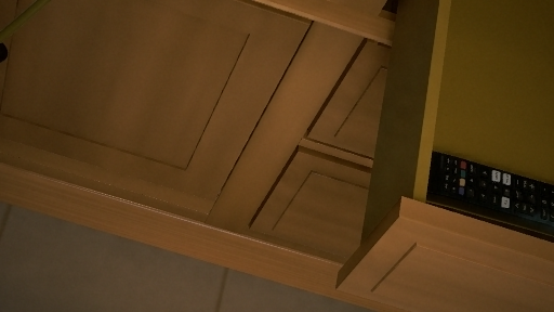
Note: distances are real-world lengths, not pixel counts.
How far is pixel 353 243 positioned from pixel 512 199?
52.3 centimetres

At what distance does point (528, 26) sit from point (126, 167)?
22.24 inches

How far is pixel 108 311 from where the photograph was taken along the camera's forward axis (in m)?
1.625

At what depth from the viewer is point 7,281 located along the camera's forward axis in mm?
1603

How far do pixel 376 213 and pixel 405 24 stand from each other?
0.206 m

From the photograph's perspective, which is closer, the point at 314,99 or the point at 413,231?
the point at 413,231

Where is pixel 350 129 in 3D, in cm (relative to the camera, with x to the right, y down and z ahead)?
(8.2, -3.0, 133.0)

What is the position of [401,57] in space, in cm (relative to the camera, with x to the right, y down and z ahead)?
(11.4, -9.0, 108.1)

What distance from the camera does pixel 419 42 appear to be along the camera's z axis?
3.397 ft

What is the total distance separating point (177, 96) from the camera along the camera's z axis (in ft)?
4.449

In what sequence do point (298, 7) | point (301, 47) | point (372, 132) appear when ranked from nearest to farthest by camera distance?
point (298, 7) → point (301, 47) → point (372, 132)

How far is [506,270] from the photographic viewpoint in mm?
920

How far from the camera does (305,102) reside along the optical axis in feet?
4.337

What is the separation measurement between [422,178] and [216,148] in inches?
21.37

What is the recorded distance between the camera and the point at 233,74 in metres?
1.293

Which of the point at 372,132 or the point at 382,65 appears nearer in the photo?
the point at 382,65

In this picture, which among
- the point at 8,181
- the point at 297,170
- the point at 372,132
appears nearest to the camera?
the point at 372,132

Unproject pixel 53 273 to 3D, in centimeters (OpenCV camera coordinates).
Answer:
(-30.8, 16.2, 162.7)

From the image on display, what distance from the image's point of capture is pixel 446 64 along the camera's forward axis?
3.735 ft

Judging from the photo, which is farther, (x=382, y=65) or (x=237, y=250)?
(x=237, y=250)

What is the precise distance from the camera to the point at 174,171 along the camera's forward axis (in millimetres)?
1497

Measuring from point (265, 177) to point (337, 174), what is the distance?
0.101 meters

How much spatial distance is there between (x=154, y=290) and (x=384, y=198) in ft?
2.405
